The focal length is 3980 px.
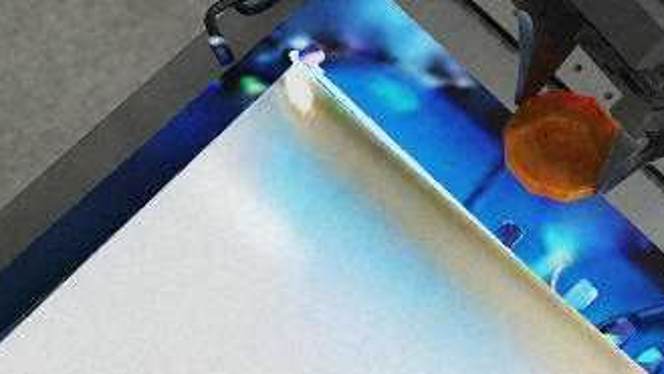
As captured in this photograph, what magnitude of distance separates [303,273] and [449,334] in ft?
0.286

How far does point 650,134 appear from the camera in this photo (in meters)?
2.023

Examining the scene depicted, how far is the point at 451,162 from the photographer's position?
2.252m

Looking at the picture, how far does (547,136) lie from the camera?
211.2 cm

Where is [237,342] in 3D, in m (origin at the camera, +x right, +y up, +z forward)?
(-0.052, -0.085, 2.166)

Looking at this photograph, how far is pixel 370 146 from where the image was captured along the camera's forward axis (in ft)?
7.243

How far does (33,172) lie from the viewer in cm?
316.5

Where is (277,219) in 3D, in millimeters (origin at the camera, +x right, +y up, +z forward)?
(-30, -18, 2193)

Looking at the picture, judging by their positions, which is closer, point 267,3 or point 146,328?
point 146,328

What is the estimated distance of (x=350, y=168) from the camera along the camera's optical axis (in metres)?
2.203

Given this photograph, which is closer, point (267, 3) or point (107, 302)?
point (107, 302)

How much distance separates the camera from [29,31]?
321.3 cm

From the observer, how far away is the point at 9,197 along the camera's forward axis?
10.362 ft

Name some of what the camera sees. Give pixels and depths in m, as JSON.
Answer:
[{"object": "orange round cap", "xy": [539, 138], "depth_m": 2.110}]

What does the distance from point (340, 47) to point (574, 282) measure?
0.641 ft

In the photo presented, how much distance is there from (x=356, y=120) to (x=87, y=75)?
1.006 metres

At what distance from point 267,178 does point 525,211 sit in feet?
0.494
